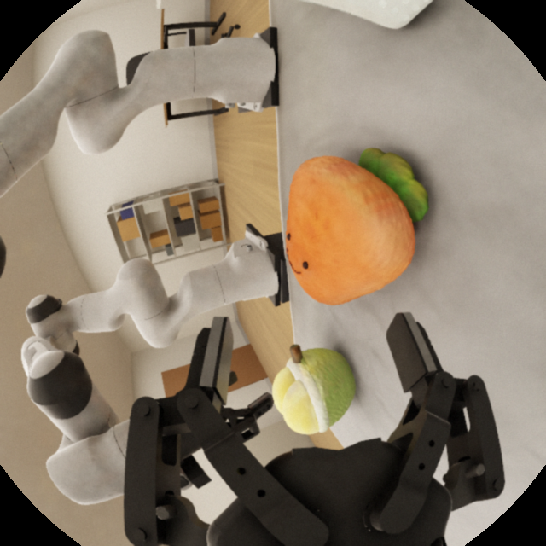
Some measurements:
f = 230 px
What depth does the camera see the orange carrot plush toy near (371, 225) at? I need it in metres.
0.168 metres
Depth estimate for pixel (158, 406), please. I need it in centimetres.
6.6 centimetres
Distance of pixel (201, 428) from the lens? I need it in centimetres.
6.2 centimetres
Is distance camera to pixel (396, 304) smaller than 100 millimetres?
No
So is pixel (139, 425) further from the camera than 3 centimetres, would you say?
Yes
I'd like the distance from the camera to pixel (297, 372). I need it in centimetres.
37.0 centimetres
